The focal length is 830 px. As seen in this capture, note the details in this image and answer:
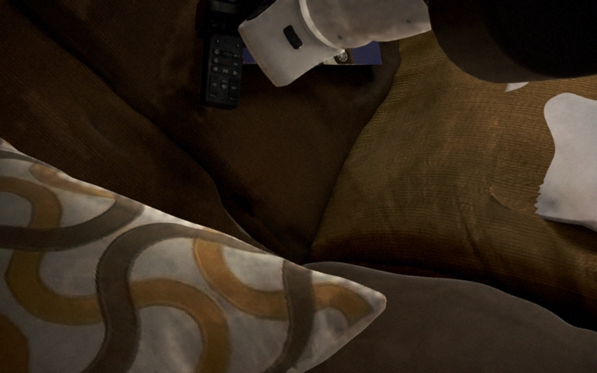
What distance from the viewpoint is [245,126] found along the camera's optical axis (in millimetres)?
985

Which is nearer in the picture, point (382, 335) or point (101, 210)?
point (101, 210)

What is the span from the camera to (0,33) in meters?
0.82

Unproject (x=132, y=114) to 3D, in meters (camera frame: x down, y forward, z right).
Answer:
(-0.079, 0.910, -0.182)

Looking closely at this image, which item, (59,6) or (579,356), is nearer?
(579,356)

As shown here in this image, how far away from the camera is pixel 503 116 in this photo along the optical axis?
92.2 centimetres

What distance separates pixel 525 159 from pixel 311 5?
12.96 inches

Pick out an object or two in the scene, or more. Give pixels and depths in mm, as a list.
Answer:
- black remote control (217,59): 885 mm

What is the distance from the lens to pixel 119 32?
2.940 feet

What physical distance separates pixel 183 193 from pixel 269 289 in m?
0.38

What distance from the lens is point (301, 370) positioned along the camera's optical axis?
1.903 ft

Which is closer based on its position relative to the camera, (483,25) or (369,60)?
(483,25)

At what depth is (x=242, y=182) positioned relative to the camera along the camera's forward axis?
984 mm

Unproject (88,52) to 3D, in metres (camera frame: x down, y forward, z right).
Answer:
(-0.142, 0.882, -0.222)

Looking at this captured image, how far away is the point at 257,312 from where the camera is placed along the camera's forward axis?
0.56 m

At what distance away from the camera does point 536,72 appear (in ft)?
0.42

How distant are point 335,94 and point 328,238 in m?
0.19

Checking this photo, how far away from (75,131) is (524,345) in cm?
49.2
